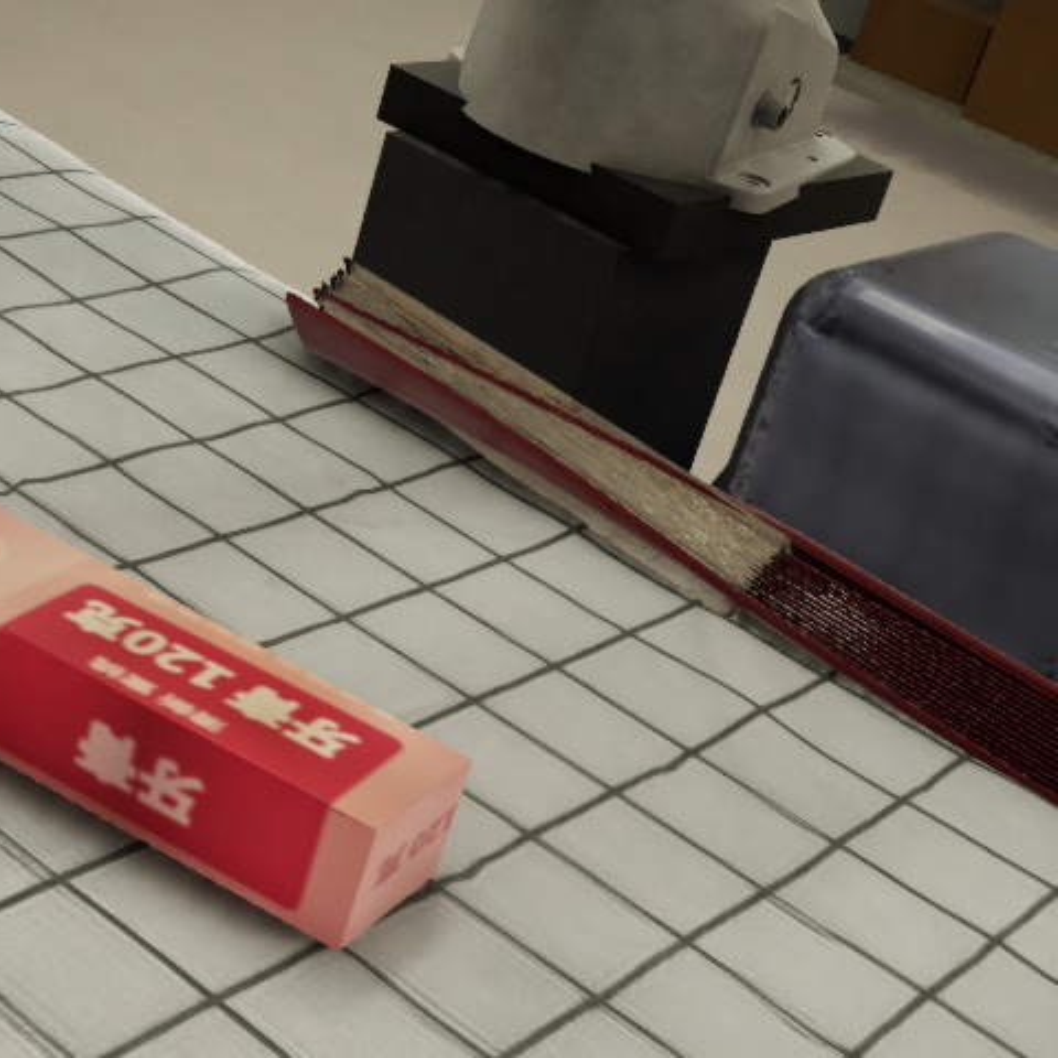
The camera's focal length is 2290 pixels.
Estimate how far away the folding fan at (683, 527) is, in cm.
71.1
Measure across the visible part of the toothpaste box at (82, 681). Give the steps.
Actual size ≈ 5.6 cm
Opposite edges: (32, 777), (136, 581)
Size in pixels = √((136 − 32)² + (777 − 581)²) = 222 px
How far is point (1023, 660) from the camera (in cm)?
92.2
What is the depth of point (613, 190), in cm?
101.5
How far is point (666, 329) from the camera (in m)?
1.077
